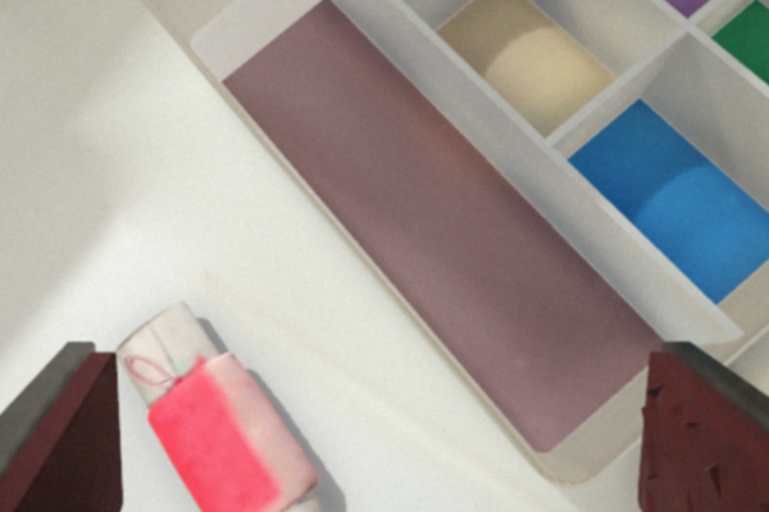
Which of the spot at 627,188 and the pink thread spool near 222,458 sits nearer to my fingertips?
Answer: the pink thread spool near 222,458
